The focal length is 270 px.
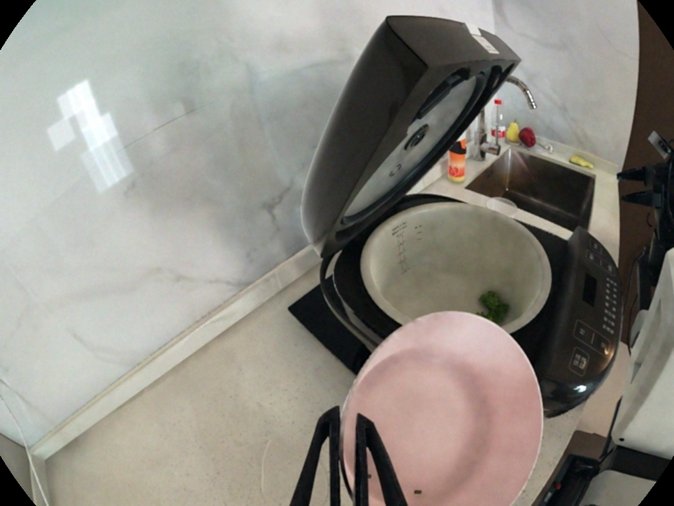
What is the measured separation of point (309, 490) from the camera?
2.60 inches

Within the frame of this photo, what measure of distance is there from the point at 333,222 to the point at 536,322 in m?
0.218

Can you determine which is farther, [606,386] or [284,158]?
[606,386]

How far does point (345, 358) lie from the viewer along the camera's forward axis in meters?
0.403

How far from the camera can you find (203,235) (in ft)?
1.352

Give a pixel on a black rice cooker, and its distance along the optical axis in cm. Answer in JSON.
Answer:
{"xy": [359, 158], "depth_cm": 14.0}

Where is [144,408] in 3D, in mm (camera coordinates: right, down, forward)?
(-369, 298, 366)

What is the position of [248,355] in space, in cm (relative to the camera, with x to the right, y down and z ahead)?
(-15.7, 18.2, 44.0)

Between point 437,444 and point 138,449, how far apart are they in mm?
509

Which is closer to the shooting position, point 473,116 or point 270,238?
point 473,116

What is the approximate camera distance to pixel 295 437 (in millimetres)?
320

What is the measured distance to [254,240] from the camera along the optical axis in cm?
48.4

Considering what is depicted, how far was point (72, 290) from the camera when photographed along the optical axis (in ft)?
0.908

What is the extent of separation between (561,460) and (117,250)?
1299 mm

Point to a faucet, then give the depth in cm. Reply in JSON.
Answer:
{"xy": [482, 147], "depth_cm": 80.0}

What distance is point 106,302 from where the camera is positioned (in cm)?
32.6

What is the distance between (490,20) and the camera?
676 millimetres

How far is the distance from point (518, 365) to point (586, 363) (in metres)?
0.097

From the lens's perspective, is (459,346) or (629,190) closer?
(459,346)
